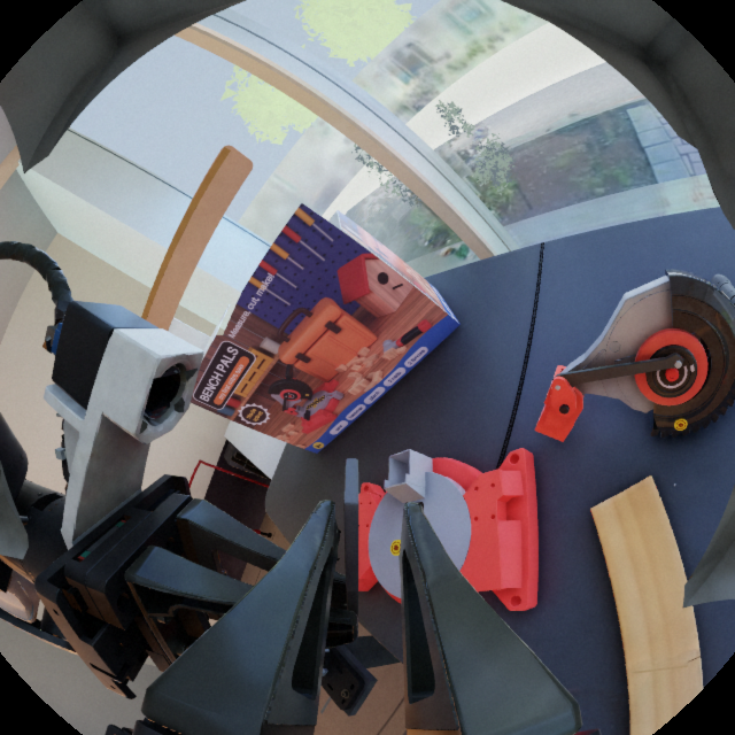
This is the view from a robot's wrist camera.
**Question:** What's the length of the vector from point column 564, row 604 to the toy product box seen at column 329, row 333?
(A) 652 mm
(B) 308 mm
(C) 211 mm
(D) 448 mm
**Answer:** (D)

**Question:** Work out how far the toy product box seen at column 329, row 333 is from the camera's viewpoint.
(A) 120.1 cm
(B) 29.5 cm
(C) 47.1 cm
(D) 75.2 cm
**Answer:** (C)

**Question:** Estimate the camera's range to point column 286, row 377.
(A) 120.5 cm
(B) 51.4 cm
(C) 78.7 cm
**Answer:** (B)

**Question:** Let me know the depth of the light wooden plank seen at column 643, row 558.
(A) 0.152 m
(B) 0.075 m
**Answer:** (A)

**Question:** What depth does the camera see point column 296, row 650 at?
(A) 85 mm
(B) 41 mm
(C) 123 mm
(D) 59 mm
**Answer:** (B)

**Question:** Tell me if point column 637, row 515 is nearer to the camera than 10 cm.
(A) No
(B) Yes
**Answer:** (A)

